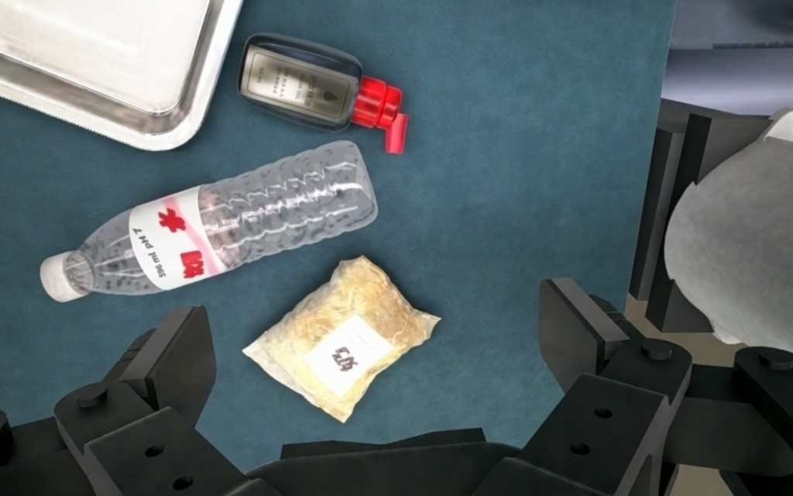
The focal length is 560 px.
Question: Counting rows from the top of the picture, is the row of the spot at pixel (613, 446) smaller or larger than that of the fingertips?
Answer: larger

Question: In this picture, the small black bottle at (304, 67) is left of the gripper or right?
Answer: left

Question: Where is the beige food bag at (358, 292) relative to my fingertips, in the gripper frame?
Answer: left 8 millimeters, down 95 millimeters, forward 243 millimeters

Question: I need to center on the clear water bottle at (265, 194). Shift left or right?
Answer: left

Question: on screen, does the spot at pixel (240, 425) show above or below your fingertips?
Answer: below

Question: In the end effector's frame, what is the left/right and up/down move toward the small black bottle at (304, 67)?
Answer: left 38 millimeters, up 62 millimeters

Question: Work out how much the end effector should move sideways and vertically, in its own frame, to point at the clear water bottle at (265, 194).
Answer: left 65 millimeters, down 15 millimeters

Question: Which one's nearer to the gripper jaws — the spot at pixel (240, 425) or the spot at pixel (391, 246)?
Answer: the spot at pixel (391, 246)

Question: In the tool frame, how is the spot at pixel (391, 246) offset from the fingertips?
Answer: right 18 millimeters, down 70 millimeters, forward 276 millimeters

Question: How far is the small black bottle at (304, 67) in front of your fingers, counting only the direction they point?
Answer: roughly 233 millimeters

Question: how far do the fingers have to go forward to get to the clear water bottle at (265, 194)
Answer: roughly 215 millimeters

